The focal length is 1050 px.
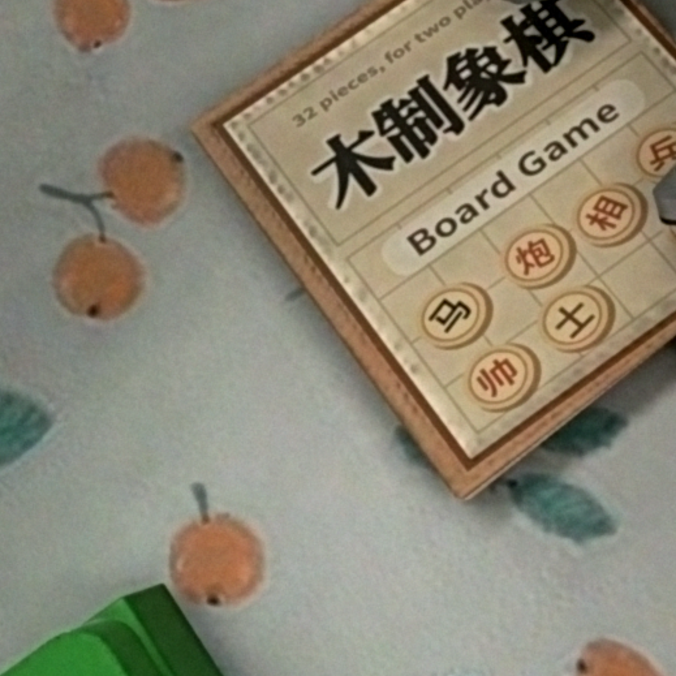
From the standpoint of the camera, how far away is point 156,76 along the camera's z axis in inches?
11.07

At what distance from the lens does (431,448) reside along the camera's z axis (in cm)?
23.9

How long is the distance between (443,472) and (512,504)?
29 millimetres

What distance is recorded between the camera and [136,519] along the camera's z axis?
0.864 feet

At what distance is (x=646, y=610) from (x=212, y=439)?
11.2cm

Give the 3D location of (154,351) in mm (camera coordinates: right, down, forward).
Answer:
(-47, 3, 269)

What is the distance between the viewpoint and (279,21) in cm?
28.1

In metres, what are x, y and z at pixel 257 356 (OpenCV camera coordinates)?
(-0.020, 0.004, 0.267)

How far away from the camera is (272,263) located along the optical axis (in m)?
0.271

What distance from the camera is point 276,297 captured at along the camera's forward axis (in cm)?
26.9

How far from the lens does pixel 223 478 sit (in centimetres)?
26.3

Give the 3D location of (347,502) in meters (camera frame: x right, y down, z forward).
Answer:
(0.002, 0.040, 0.261)

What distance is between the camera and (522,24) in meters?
0.254

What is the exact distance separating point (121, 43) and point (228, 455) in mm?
115

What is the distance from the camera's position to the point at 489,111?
0.823 feet
